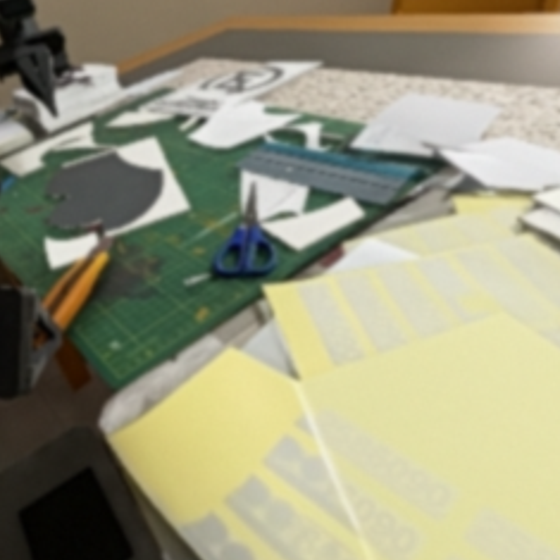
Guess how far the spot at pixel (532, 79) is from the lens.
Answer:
The spot at pixel (532, 79) sits about 689 millimetres away.
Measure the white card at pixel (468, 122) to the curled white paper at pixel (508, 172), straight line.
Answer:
~98 millimetres
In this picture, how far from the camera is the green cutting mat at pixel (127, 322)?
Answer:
396 millimetres or so.
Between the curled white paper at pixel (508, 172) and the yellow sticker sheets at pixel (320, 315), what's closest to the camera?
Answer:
The yellow sticker sheets, it seems.
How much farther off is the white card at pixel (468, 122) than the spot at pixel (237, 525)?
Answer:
It's 302 millimetres farther away.
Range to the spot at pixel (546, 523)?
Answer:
Maybe 253 millimetres.
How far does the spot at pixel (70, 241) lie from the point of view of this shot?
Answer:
It's 501 millimetres away.
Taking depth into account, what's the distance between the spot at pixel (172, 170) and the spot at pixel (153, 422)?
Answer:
Close to 400 millimetres.
